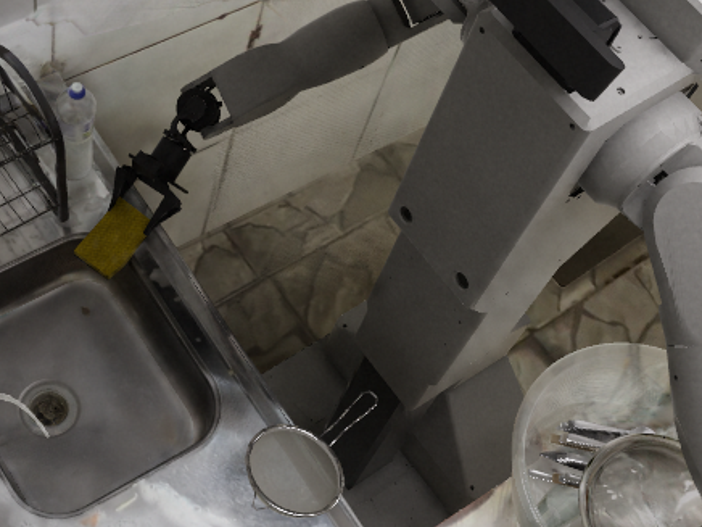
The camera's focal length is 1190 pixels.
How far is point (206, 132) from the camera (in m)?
1.93
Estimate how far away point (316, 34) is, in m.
1.89
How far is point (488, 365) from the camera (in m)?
2.38
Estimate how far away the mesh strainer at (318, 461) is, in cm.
183.6
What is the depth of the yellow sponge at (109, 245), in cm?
199.9
